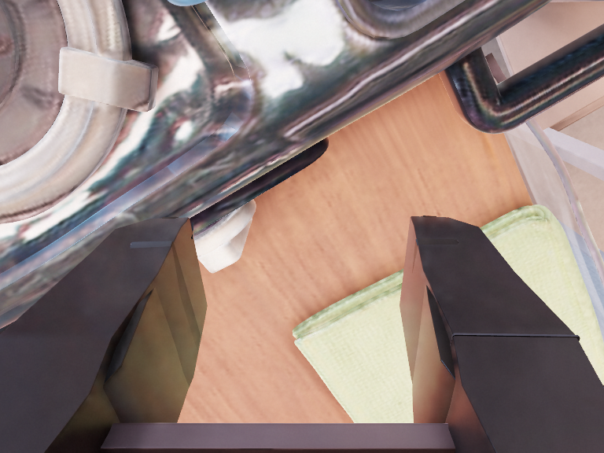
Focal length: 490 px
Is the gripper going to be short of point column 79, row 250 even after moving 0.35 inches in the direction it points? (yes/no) Yes
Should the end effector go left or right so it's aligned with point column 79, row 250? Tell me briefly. I'm going with left.
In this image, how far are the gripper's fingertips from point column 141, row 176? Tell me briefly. It's 2.0 inches.
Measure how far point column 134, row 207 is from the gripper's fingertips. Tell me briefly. roughly 1.9 inches
